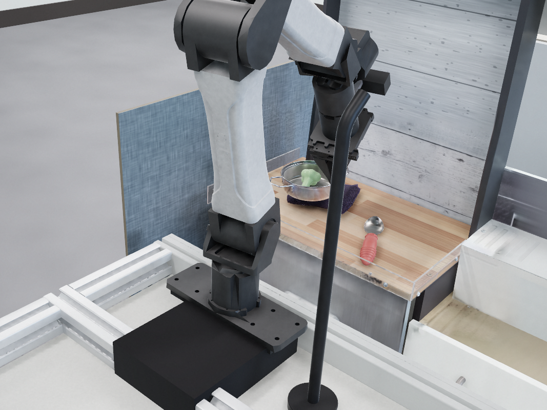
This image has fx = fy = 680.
Query: Which of the point at (441, 192) and the point at (546, 123) is at the greater distance from the camera?
Result: point at (546, 123)
Query: Which of the point at (540, 122) and the point at (372, 49) is at the greater distance from the camera?
Result: point at (540, 122)
Query: Which of the spoon at pixel (374, 228) and the point at (221, 335) is at the greater distance from the camera?
Result: spoon at pixel (374, 228)
Query: Range to the point at (504, 65) (centimetres)? Just the number.
Result: 100.5
Query: How much distance lies between the point at (221, 335) and the point at (362, 304), point to point (centimetres)? Just the number.
Result: 27.7
Query: How far from the camera would you say the point at (362, 304) is (centimetres)? Just the number.
Result: 103.9
Query: The point at (372, 49) and the point at (504, 65): distance (centimetres)? Just the number.
Result: 19.5
